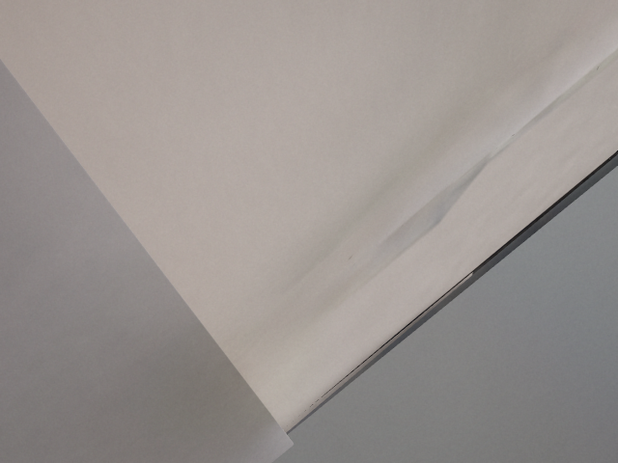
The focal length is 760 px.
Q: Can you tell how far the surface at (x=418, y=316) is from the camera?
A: approx. 3.21 meters
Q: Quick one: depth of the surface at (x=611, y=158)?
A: approx. 3.49 meters
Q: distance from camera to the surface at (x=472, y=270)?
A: approx. 3.27 meters
